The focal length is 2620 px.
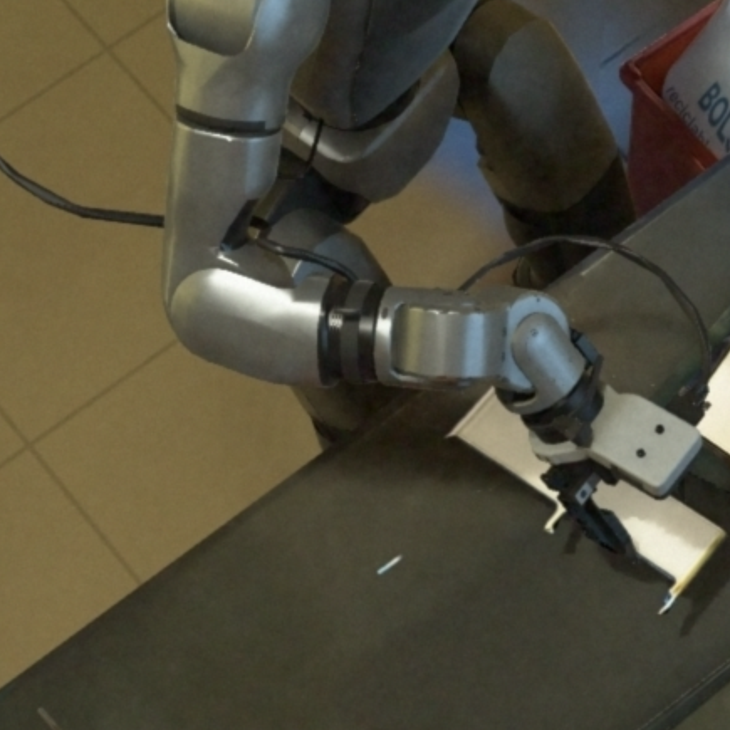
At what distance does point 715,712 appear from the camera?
5.406 ft

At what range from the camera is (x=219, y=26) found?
152.2 cm

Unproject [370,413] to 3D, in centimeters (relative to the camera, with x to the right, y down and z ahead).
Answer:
(0.4, 3.6, 194.0)

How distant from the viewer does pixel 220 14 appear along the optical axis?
1518mm

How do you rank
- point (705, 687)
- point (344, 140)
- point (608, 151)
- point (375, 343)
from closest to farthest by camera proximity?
point (375, 343), point (705, 687), point (344, 140), point (608, 151)

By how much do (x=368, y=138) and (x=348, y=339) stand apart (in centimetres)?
34.4

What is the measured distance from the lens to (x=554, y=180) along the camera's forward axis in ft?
6.601

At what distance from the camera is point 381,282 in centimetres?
191.8

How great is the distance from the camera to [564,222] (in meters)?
2.051

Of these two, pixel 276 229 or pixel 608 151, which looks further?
pixel 608 151

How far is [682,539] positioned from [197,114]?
424 mm

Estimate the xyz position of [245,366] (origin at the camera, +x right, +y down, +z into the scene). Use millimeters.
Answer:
(-72, 1, 1584)

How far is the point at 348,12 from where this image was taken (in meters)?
1.588

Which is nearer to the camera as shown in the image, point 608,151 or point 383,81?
point 383,81

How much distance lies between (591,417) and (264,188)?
248mm

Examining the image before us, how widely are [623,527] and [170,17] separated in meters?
0.430

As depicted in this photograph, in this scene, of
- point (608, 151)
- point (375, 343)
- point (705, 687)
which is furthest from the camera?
point (608, 151)

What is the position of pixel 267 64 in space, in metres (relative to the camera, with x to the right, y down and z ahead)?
(-0.057, -0.175, 1.522)

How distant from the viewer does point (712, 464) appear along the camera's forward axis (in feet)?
5.742

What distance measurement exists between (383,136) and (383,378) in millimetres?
348

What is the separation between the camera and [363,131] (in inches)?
73.61

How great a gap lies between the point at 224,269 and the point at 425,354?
0.134m

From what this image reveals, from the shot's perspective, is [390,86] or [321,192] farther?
[321,192]
